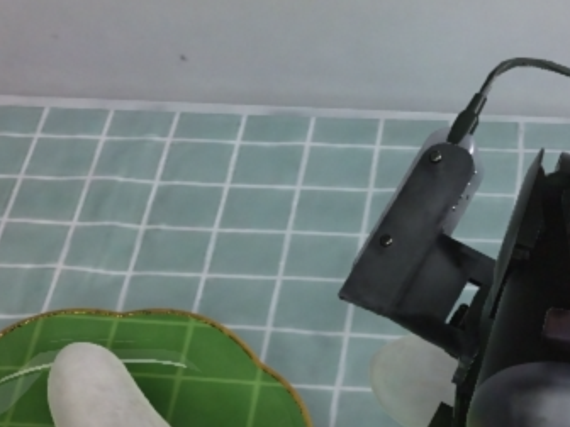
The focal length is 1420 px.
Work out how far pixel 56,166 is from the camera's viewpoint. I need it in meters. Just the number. 0.970
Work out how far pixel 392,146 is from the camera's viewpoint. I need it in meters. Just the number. 0.946
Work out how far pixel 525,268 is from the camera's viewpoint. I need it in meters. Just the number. 0.453
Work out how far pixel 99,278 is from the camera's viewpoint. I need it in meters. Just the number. 0.895
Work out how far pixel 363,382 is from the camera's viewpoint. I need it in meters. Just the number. 0.819
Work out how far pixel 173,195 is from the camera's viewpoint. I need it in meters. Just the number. 0.938
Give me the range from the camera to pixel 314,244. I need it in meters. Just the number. 0.895
